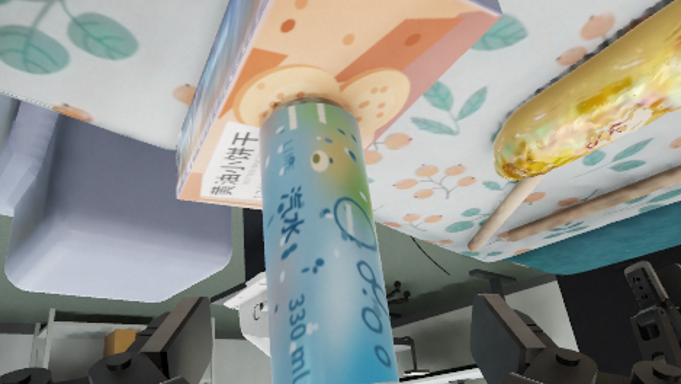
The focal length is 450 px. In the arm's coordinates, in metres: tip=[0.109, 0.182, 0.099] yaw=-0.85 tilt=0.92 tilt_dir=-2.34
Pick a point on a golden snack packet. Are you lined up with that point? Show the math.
Golden snack packet: at (614, 88)
Going straight down, the gripper lands at: (311, 54)
Error right in the image ≈ 0.181 m
Error up in the image ≈ -0.065 m
Image right, in the arm's axes = (cos(yaw), sin(yaw)) = (cos(-0.85), sin(-0.85)) = (0.660, -0.751)
Image up, in the arm's axes = (-sin(yaw), cos(yaw)) = (0.751, 0.660)
Move = error right · image right + error up · image up = 0.181 · (0.660, -0.751) + (-0.065) · (0.751, 0.660) = (0.071, -0.179) m
Goal = tip + move = (0.109, 0.182) + (0.071, -0.179) = (0.180, 0.003) m
Distance to move = √(0.071² + (-0.179)²) = 0.193 m
Lined up (within 0.02 m)? 0.193 ≥ 0.02, so no
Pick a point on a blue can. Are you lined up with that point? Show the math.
Blue can: at (339, 264)
Going straight down, the gripper lands at: (311, 54)
Error right in the image ≈ 0.002 m
Error up in the image ≈ -0.025 m
Image right, in the arm's axes = (cos(yaw), sin(yaw)) = (cos(-0.85), sin(-0.85)) = (0.660, -0.751)
Image up, in the arm's axes = (-sin(yaw), cos(yaw)) = (0.751, 0.660)
Move = error right · image right + error up · image up = 0.002 · (0.660, -0.751) + (-0.025) · (0.751, 0.660) = (-0.017, -0.018) m
Goal = tip + move = (0.109, 0.182) + (-0.017, -0.018) = (0.092, 0.164) m
Distance to move = √((-0.017)² + (-0.018)²) = 0.025 m
Lined up (within 0.02 m)? 0.025 ≥ 0.02, so no
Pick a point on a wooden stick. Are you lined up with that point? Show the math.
Wooden stick: at (498, 220)
Going straight down, the gripper lands at: (311, 54)
Error right in the image ≈ 0.194 m
Error up in the image ≈ -0.301 m
Image right, in the arm's axes = (cos(yaw), sin(yaw)) = (cos(-0.85), sin(-0.85)) = (0.660, -0.751)
Image up, in the arm's axes = (-sin(yaw), cos(yaw)) = (0.751, 0.660)
Move = error right · image right + error up · image up = 0.194 · (0.660, -0.751) + (-0.301) · (0.751, 0.660) = (-0.098, -0.344) m
Goal = tip + move = (0.109, 0.182) + (-0.098, -0.344) = (0.011, -0.162) m
Distance to move = √((-0.098)² + (-0.344)²) = 0.358 m
Lined up (within 0.02 m)? 0.358 ≥ 0.02, so no
